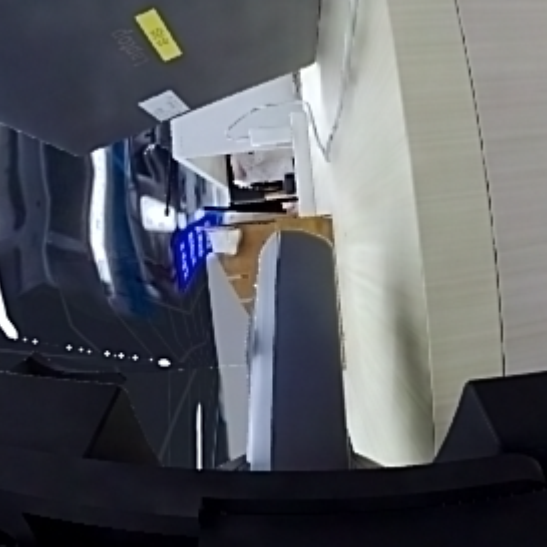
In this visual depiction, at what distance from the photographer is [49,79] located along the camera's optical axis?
305 mm

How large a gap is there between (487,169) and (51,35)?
0.770ft

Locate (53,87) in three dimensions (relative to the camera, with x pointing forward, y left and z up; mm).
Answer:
(318, 148, 118)

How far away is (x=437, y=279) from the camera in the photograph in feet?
0.531

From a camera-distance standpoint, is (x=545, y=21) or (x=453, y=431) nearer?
(x=453, y=431)

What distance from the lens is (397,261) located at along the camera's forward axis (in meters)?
0.201

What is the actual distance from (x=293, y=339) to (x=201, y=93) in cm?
33.6

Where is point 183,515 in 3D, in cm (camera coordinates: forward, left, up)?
(3.8, 0.7, -1.9)

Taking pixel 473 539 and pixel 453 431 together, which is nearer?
pixel 473 539

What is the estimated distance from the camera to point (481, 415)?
48 mm

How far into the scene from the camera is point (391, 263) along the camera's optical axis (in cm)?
21.5

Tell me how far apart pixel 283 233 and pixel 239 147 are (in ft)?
2.583

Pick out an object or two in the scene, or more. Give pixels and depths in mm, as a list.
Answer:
- grey card reader [303,385]: 150 mm

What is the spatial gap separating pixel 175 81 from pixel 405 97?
0.278m

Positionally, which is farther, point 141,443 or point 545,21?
point 545,21

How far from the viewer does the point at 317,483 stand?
0.041m

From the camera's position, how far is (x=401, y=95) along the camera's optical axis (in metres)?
0.159

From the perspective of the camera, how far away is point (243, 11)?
314 millimetres
